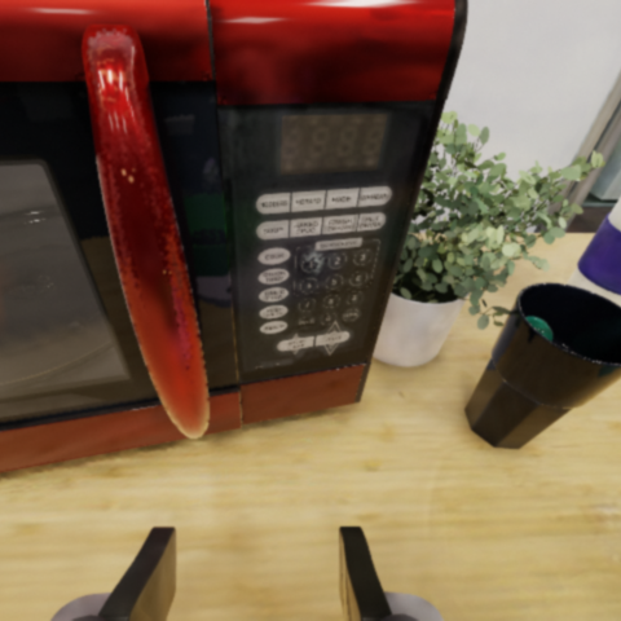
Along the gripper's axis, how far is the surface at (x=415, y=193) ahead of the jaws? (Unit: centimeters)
I'd say 6.3 cm.
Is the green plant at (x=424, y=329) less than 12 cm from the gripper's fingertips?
No.
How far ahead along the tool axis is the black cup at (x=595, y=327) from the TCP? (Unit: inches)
5.6 in ahead.
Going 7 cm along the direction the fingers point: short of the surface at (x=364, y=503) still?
Yes.
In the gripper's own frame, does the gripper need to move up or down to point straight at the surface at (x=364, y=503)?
To aim directly at the surface at (x=364, y=503), the end effector must shift, in its own frame, down.
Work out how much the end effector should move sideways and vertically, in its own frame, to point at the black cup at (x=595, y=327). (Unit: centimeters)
Move the gripper 23.6 cm to the right and 7.2 cm up.
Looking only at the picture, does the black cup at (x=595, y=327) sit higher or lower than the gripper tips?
The black cup at (x=595, y=327) is higher in the picture.
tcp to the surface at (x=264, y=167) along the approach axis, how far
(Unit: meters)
Looks like 0.037 m.
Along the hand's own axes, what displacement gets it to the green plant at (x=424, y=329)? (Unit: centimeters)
In the end effector's own frame, reaching the green plant at (x=424, y=329) takes a move of 13.7 cm to the right, 7.1 cm up and 20.6 cm forward.
